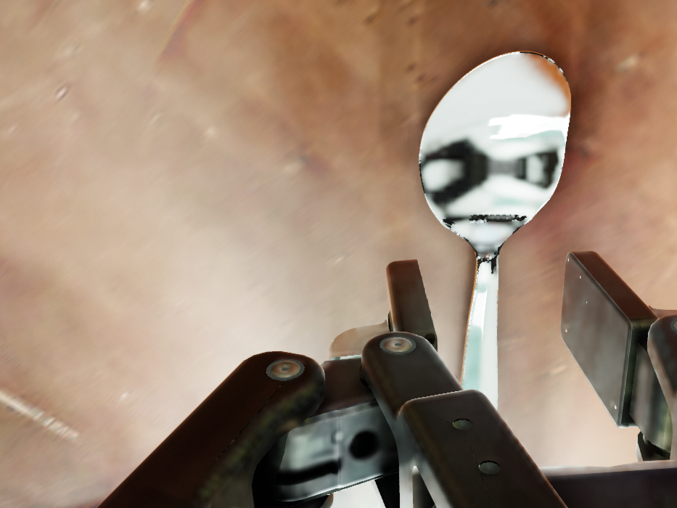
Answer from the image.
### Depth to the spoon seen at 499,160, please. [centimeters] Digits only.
16.3

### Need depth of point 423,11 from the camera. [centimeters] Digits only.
14.6

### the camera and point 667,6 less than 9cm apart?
no

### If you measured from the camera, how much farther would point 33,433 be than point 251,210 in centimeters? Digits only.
4.1

